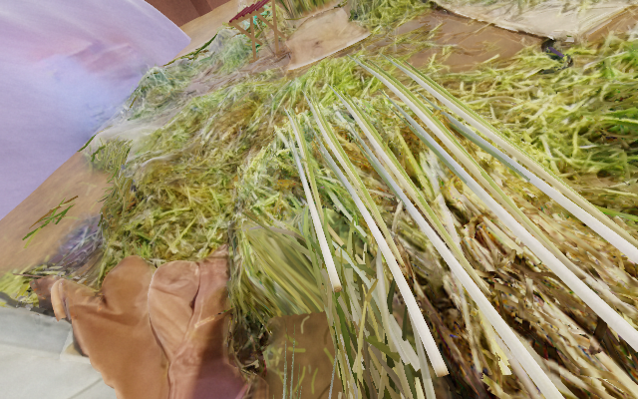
**Is the flat tan slab @ x=336, y=31 more than 300 cm from where the picture was taken? Write 1 for yes and 0 for no.**
0

**What's the depth to pixel x=371, y=272?**
20.8 cm from the camera.

**Distance from camera: which is greater, pixel x=124, y=200 or pixel x=545, y=82?**
Pixel x=124, y=200, it's more distant.

**If I'm looking through this camera, how far away is pixel x=202, y=250?**
Somewhere near 64.8 cm.

